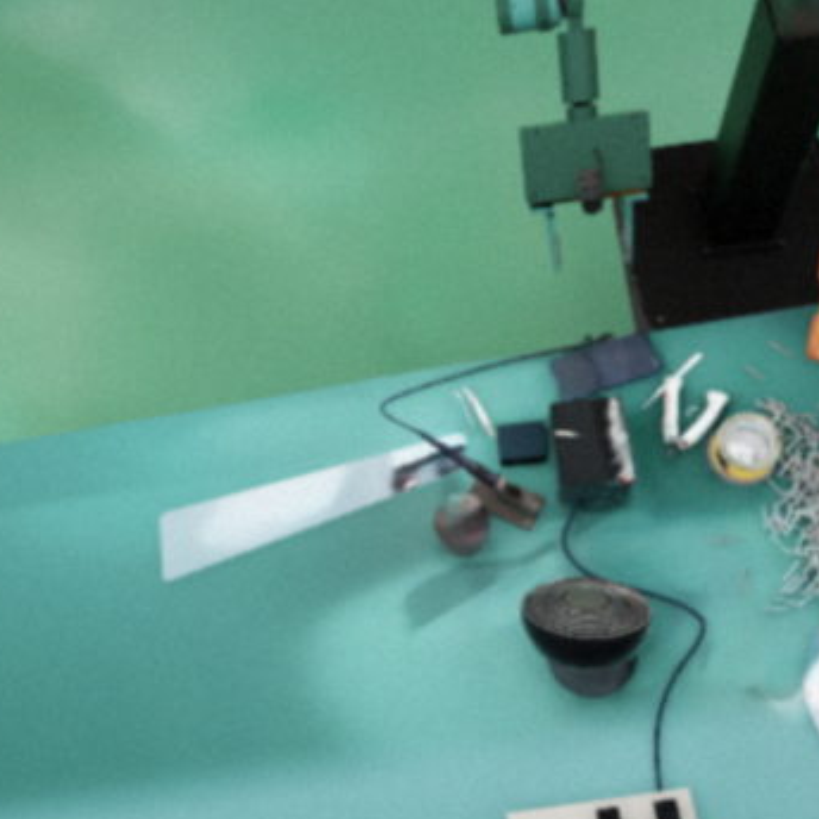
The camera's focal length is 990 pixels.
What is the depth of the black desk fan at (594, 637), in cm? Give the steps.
Real size ≈ 17.6 cm
Edges: (521, 610), (637, 653)
Size in the image = √((637 − 521)² + (653 − 610)²) = 124 px
Distance from the camera = focal length × real size / size in the image = 990 × 17.6 / 124 = 140.5 cm
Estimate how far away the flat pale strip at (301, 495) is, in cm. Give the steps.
Real size ≈ 8.9 cm
Edges: (295, 477), (313, 525)
Size in the image = √((313 − 295)² + (525 − 477)²) = 51 px
Distance from the camera = focal length × real size / size in the image = 990 × 8.9 / 51 = 172.8 cm
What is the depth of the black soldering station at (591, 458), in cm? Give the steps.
Real size ≈ 15.6 cm
Edges: (583, 400), (597, 499)
Size in the image = √((597 − 583)² + (499 − 400)²) = 100 px
Distance from the camera = focal length × real size / size in the image = 990 × 15.6 / 100 = 154.4 cm
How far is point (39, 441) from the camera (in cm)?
174.4
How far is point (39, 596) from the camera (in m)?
1.642
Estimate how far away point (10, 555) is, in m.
1.674
